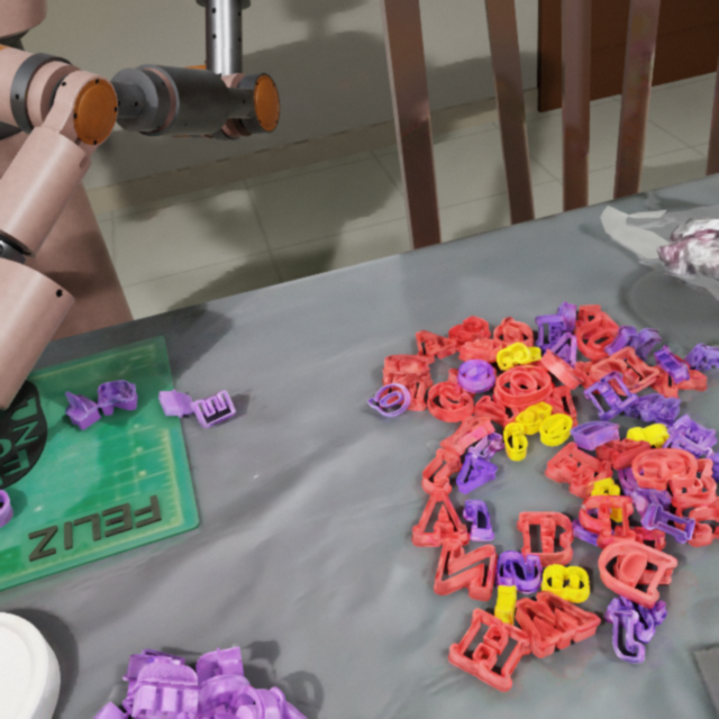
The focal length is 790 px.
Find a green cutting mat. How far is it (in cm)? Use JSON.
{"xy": [81, 481], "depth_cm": 54.2}
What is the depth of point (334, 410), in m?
0.57
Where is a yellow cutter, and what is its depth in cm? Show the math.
Pixel: (500, 357)
Opposite edges: (497, 362), (529, 350)
Size in the image = √((529 − 497)² + (362 − 350)²) = 34 px
Real size ≈ 2.4 cm
Depth = focal length × real size ÷ size in the image = 790 × 2.4 ÷ 34 = 55.8 cm
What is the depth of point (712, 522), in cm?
45.4
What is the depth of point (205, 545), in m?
0.49
